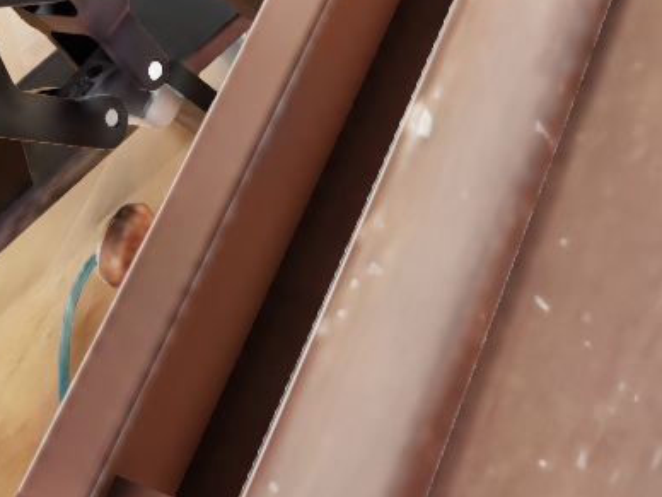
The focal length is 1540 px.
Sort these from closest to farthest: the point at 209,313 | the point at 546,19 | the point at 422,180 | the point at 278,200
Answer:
the point at 422,180
the point at 546,19
the point at 209,313
the point at 278,200

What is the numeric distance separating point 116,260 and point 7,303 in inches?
26.23

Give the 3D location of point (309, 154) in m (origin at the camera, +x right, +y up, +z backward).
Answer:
(-0.006, 0.028, -0.461)

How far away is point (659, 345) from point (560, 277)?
25mm

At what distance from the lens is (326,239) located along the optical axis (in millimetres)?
480

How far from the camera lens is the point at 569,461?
319 millimetres

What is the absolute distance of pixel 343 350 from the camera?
301 mm

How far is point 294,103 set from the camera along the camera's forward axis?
41.5 centimetres

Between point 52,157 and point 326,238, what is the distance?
0.537 m

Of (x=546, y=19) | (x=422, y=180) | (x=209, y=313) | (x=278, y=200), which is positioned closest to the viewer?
(x=422, y=180)

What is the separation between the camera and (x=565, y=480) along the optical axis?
12.50 inches

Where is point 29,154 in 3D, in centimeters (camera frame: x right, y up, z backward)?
(-19.4, 6.0, -98.5)

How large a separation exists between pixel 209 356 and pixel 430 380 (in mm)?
123

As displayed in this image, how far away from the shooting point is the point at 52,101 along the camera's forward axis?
0.383 m

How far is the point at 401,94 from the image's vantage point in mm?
506

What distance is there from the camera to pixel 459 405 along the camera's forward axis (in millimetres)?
316

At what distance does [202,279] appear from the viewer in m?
0.380

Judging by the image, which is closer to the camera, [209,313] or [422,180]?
[422,180]

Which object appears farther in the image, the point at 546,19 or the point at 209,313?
the point at 209,313

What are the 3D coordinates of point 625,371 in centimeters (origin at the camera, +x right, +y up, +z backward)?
(6.2, -2.6, -32.9)

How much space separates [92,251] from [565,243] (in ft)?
2.538

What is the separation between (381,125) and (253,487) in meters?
0.233

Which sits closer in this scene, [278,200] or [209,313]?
[209,313]
